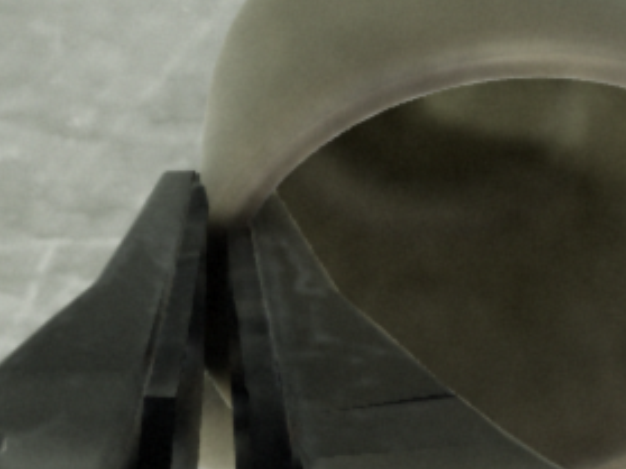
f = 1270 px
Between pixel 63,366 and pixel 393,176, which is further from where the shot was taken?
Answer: pixel 393,176
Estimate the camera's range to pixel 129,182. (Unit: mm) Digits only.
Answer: 251
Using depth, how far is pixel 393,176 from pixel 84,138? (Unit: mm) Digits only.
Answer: 81
